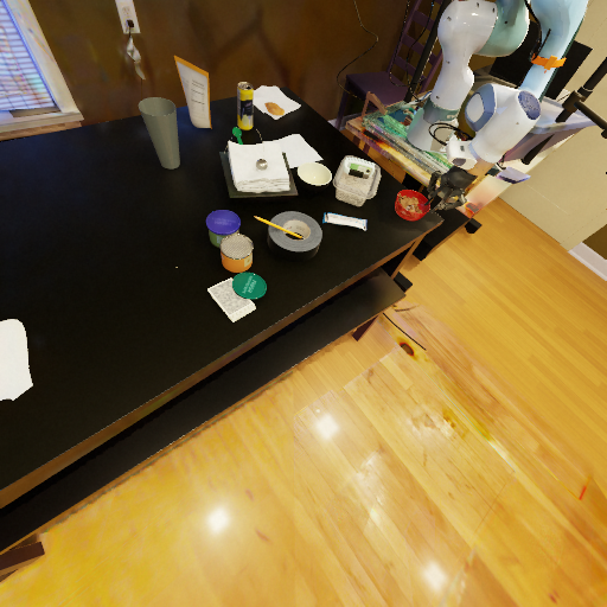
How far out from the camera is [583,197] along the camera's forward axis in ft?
6.89

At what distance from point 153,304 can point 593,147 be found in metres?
2.78

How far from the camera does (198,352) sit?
67.0cm

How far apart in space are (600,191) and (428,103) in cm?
187.3

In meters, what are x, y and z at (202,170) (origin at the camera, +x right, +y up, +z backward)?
(-0.335, 0.440, -0.980)

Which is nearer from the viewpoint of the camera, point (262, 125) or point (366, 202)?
point (366, 202)

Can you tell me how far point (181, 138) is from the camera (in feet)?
3.44

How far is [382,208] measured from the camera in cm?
103.7

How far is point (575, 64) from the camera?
122.7cm

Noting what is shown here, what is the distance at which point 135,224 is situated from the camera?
32.35 inches

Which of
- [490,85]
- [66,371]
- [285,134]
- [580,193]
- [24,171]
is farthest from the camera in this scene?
[580,193]

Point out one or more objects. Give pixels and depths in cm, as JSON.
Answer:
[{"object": "dark napkin tray", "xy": [251, 196], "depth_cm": 89.3}, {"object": "tin can", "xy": [242, 254], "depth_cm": 75.7}, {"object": "red bowl", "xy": [422, 199], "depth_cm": 104.4}, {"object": "tall cup", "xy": [167, 144], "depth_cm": 87.8}]

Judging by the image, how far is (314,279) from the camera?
830mm

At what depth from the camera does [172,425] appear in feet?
2.77

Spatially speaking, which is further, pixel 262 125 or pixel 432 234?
pixel 432 234

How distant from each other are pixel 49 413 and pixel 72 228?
0.48m

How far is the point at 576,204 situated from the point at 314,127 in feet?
7.02

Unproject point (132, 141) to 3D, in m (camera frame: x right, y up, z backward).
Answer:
(-0.573, 0.541, -0.994)
